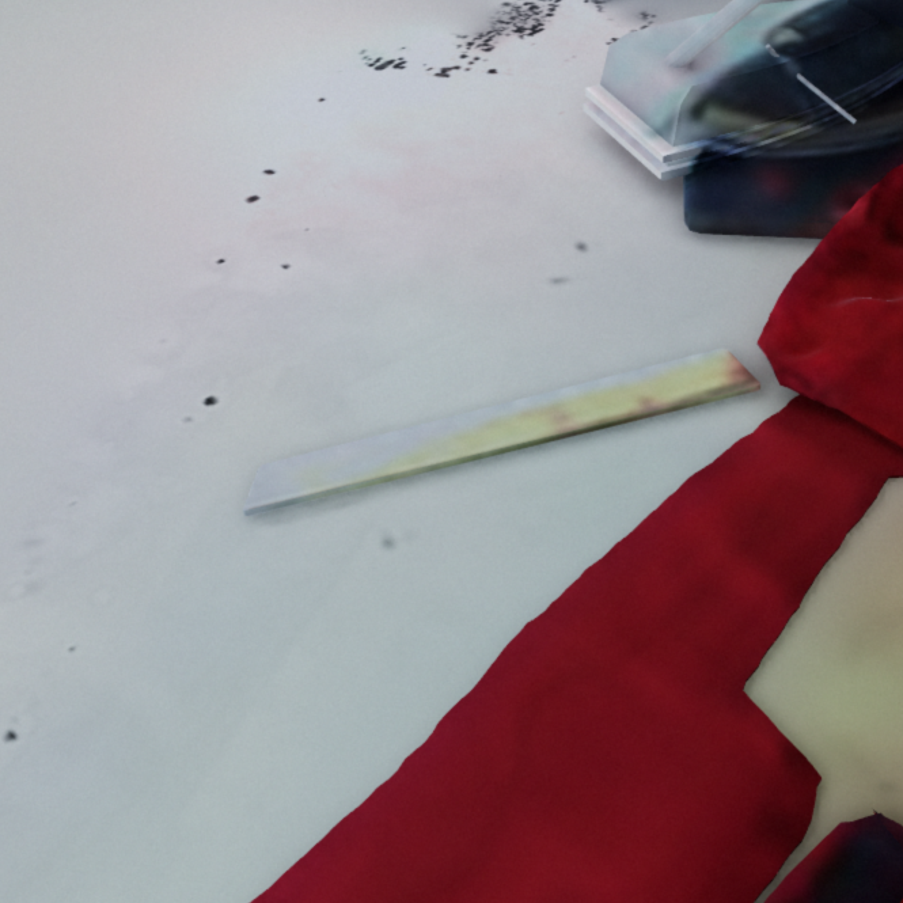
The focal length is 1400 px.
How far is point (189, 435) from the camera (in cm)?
69.2
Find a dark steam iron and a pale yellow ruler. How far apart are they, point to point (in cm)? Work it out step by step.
Dark steam iron: pixel (649, 94), depth: about 86.0 cm
Pale yellow ruler: pixel (683, 372), depth: about 72.8 cm
Offset in the image plane: about 17.6 cm
Depth offset = 86.0 - 72.8 = 13.2 cm
Straight-line distance = sqrt(offset in the image plane^2 + depth offset^2) = sqrt(17.6^2 + 13.2^2) = 22.0 cm
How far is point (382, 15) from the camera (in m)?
1.05
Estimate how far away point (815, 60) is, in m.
0.87
